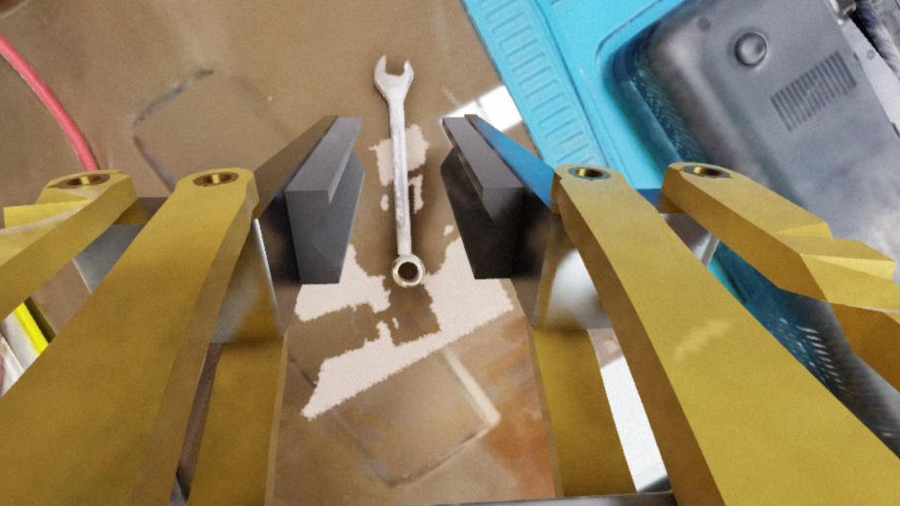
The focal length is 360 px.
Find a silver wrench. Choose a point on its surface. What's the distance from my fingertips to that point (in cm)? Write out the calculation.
Where the fingertips would meet: at (402, 146), depth ≈ 12.8 cm
Silver wrench: at (392, 83), depth ≈ 15.7 cm
Forward = object depth - fingertip depth = 15.7 - 12.8 = 2.9 cm
Right of the fingertips ≈ -0.6 cm
Down from the fingertips ≈ -3.4 cm
Distance = √(forward² + right² + down²) = √(2.9² + (-0.6)² + (-3.4)²) = 4.5 cm
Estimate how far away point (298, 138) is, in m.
0.09
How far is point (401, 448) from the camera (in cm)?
17.9
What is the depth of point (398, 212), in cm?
16.3
